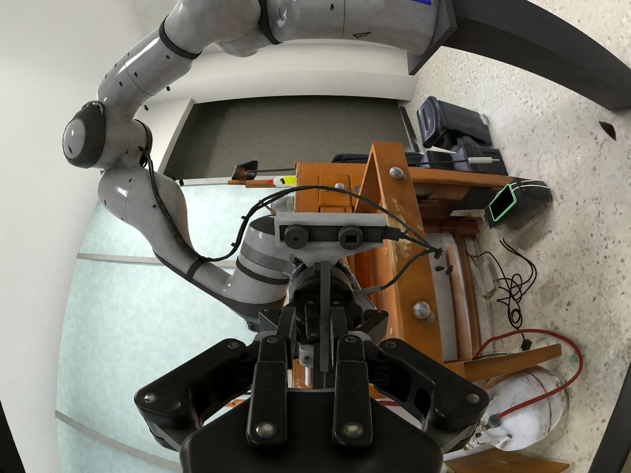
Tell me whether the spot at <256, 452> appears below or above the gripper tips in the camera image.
The spot at <256, 452> appears below the gripper tips in the camera image.
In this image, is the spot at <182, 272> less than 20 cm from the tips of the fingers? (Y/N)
N
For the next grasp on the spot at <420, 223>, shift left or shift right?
Right!
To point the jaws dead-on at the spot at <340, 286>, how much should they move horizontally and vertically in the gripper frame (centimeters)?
It's 2.9 cm to the right and 2.5 cm down in the gripper's frame.
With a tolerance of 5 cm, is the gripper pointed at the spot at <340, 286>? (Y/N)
Y
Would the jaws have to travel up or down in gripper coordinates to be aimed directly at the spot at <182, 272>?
The gripper should go down.
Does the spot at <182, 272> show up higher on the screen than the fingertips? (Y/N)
Y.
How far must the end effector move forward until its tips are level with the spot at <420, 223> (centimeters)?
It's 35.2 cm.
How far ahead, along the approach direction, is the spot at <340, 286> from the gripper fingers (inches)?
4.7 in ahead.
